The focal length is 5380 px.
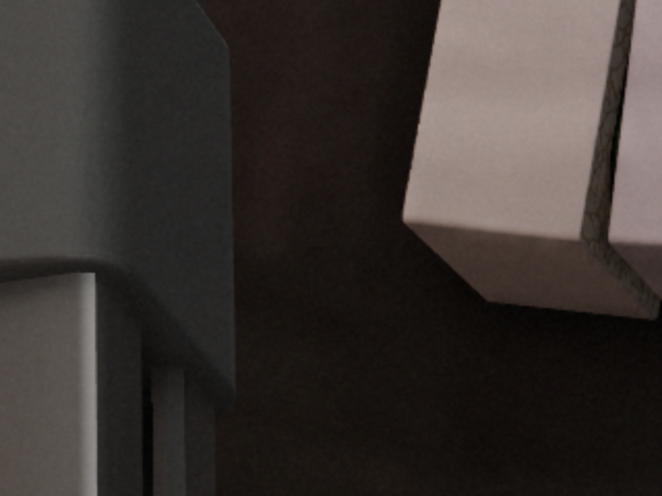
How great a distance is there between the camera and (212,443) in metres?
0.279

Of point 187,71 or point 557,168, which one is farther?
point 557,168

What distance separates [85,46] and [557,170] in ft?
1.073

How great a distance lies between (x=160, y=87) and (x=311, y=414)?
14.22 inches

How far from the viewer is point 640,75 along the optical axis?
592 millimetres

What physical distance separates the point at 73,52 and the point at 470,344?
36.5 centimetres

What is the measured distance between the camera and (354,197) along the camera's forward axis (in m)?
0.639

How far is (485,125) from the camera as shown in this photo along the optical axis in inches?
23.46

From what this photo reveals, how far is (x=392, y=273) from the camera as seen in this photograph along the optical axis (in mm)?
635

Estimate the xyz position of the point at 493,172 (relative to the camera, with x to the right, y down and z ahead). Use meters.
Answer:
(0.018, -0.008, 0.594)

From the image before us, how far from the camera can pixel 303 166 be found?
64.2 centimetres

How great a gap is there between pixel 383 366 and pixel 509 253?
1.43 inches

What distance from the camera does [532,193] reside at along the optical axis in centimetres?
59.2

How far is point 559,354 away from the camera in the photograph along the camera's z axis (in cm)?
62.7

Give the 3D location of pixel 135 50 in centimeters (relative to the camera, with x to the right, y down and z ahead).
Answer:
(-1.0, -1.0, 27.0)

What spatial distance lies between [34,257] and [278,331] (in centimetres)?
37.5

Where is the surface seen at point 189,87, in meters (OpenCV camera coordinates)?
(-0.007, -0.008, 0.279)

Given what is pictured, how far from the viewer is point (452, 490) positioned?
24.65 inches
